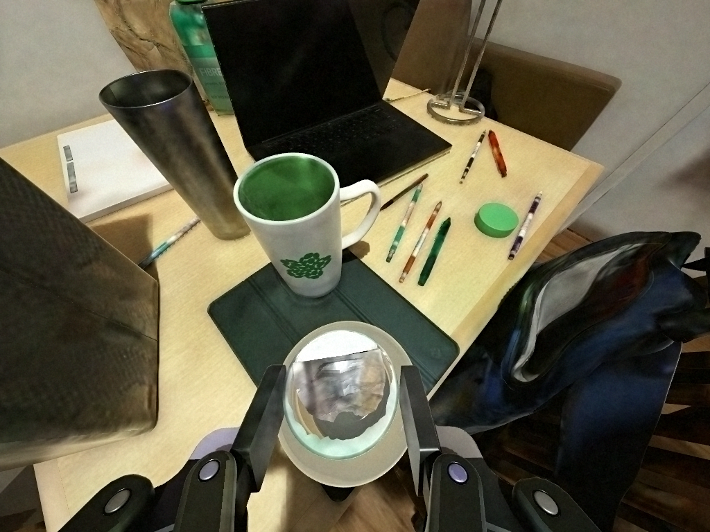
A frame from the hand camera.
Which of the jar at [359, 445] or the white mug at [281, 185] is the shorter distance from the camera?
A. the white mug
B. the jar
Answer: B. the jar
From this vantage point, how far off is the metal stand at [482, 2]?
A. 0.205 meters
B. 0.424 meters
C. 0.099 meters
Answer: B. 0.424 meters
How far does the camera sit from the metallic tumbler at [179, 116]?
A. 0.155 meters
B. 0.221 meters
Answer: B. 0.221 meters
camera to the surface at [455, 268] distance pls
A. 0.342 meters
B. 0.160 meters
Answer: A. 0.342 meters
Which of the surface at [148, 268] and the surface at [426, 158] is at the front, depth-wise?
A. the surface at [148, 268]
B. the surface at [426, 158]
Answer: A. the surface at [148, 268]
I want to know how far the jar at [359, 445] is from the green lid at [493, 222].
A. 0.741 meters
B. 0.371 meters
Answer: B. 0.371 meters
Judge whether the multicoloured pencil at [531, 215] lies more than 0.8 meters away from the camera.
A. Yes
B. No
Answer: B. No
Distance from the surface at [28, 296] to the metal stand at [482, 2]?
A. 1.057 meters
B. 0.720 meters
Answer: B. 0.720 meters
